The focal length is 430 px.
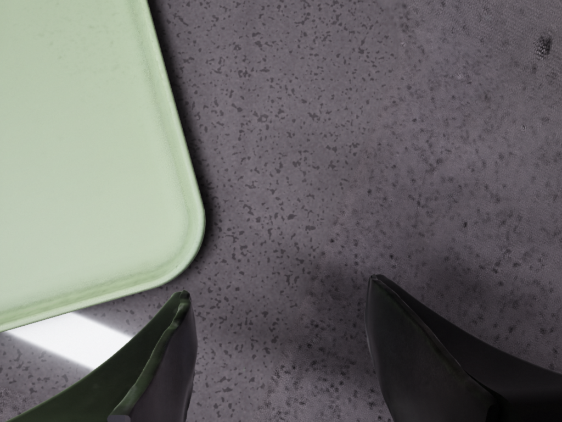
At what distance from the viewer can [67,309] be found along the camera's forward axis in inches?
8.01

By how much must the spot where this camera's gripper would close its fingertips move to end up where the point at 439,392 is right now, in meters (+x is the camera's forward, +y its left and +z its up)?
(-0.047, -0.029, -0.005)

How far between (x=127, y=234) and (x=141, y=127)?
58 millimetres

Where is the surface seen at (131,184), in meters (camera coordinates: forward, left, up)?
(0.227, 0.079, 0.014)

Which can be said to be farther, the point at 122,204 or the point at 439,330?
the point at 122,204

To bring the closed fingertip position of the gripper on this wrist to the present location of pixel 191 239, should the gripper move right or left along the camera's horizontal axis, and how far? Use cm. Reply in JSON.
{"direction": "left", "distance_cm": 4.6}

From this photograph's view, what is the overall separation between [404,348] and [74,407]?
0.217 ft

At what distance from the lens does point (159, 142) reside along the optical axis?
9.13 inches

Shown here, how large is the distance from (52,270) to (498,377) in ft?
0.694

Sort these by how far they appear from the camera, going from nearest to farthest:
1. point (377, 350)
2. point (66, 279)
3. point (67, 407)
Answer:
point (67, 407) < point (377, 350) < point (66, 279)

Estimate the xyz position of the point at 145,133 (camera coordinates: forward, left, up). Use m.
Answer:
(0.232, 0.073, 0.041)

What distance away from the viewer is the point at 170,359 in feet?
0.301

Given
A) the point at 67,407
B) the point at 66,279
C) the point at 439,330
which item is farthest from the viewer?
the point at 66,279

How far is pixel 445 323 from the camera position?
0.303 feet

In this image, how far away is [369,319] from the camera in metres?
0.119

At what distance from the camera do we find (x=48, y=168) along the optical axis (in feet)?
0.733

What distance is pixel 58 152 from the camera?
0.225 meters

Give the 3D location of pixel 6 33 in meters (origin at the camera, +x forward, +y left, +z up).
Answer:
(0.230, 0.146, 0.095)

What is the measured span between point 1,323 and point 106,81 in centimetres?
13.1

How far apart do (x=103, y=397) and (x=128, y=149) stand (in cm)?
17.9

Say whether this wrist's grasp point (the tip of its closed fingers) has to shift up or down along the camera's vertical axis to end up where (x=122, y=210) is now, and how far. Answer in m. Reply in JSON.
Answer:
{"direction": "up", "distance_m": 0.029}

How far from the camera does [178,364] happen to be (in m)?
0.098

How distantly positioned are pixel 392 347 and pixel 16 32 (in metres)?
0.247

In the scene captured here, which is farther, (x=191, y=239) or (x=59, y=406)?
(x=191, y=239)

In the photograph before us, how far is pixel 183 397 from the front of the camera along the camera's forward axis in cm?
10.2

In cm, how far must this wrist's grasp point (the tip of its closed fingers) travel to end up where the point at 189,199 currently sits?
11.6

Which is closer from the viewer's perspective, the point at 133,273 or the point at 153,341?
the point at 153,341
